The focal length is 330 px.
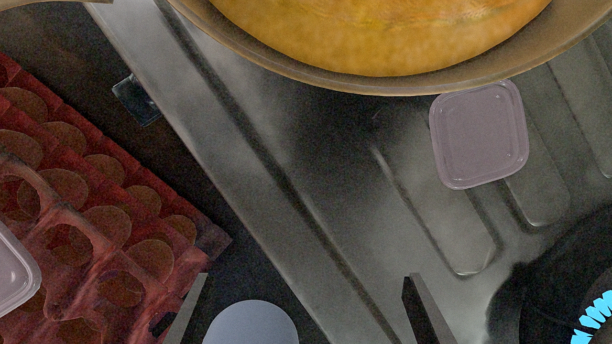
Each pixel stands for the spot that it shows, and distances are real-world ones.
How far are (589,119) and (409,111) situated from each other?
0.15 metres

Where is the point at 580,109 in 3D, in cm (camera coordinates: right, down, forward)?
(22.7, -5.2, 27.1)

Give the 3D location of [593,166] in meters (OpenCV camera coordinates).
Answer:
(0.246, -0.005, 0.280)

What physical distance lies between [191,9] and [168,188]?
235mm

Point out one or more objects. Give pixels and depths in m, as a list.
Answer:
- clear lid (471,155): 0.269 m

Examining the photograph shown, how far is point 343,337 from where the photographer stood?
281 mm

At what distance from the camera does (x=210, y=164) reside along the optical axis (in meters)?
0.25

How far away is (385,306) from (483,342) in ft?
0.33

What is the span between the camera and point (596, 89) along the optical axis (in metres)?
0.27

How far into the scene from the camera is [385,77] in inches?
7.42

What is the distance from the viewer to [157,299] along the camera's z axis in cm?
24.1

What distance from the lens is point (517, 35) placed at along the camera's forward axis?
18.8cm

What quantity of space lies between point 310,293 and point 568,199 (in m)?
0.24

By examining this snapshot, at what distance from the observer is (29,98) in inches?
11.96

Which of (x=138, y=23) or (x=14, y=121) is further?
(x=14, y=121)

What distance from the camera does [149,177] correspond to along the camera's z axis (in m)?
0.34

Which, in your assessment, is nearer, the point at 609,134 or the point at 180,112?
the point at 180,112

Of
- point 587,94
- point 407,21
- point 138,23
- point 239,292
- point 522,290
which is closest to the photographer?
point 407,21
